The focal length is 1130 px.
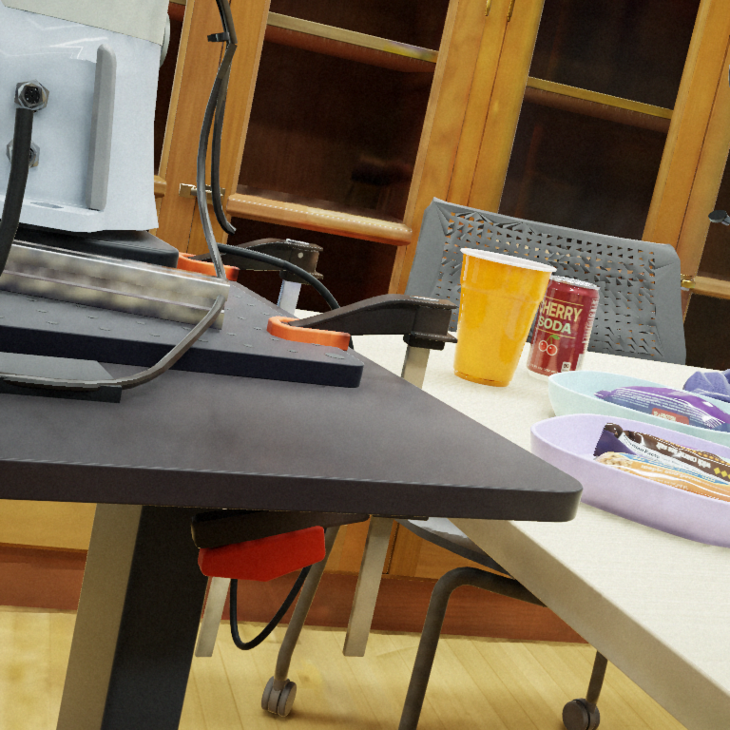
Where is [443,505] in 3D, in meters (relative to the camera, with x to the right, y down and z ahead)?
(0.032, 0.057, 0.463)

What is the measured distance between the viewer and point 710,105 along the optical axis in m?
2.077

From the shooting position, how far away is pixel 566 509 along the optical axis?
0.494m

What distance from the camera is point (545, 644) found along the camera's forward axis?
7.533ft

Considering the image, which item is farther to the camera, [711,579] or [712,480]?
[712,480]

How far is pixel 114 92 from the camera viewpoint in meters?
0.589

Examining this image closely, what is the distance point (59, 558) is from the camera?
200.6 centimetres

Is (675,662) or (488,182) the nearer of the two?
(675,662)

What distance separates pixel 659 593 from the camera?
0.582 metres

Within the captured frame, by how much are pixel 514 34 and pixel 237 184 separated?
0.544 meters

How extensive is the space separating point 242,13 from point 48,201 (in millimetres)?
1312

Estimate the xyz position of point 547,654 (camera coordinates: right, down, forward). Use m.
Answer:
(0.364, 0.576, 2.253)

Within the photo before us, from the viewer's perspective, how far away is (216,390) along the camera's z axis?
1.752 ft

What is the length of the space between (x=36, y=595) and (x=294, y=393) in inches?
62.94

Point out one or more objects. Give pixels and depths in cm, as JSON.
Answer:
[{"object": "orange cup", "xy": [488, 351], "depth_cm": 105.9}]

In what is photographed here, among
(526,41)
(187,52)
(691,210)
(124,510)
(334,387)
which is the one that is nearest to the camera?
(334,387)

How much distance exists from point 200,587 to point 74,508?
4.249 ft

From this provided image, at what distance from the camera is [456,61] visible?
193.3 centimetres
